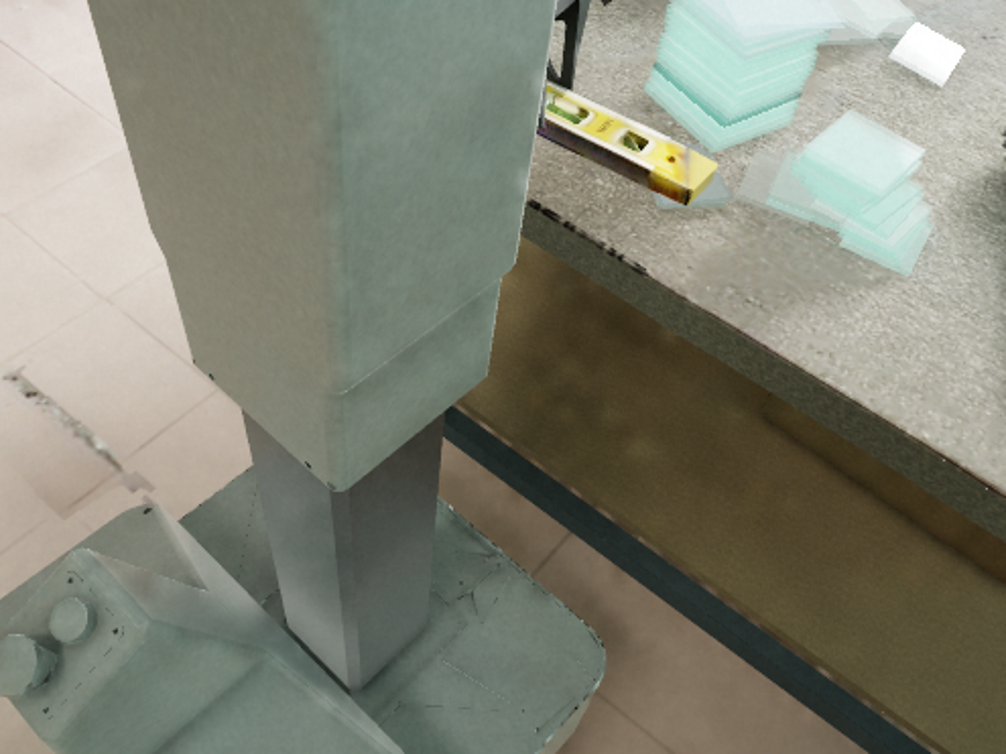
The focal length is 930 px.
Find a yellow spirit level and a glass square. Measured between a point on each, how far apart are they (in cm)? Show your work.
Yellow spirit level: pixel (590, 122), depth ≈ 70.2 cm
Glass square: pixel (876, 169), depth ≈ 70.0 cm
Offset in the image plane ≈ 21.8 cm
Depth offset = 70.2 − 70.0 = 0.2 cm
Total distance = √(offset in the image plane² + depth offset²) = √(21.8² + 0.2²) = 21.8 cm
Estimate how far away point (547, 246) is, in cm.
75.7
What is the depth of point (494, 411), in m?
1.289
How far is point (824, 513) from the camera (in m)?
1.236
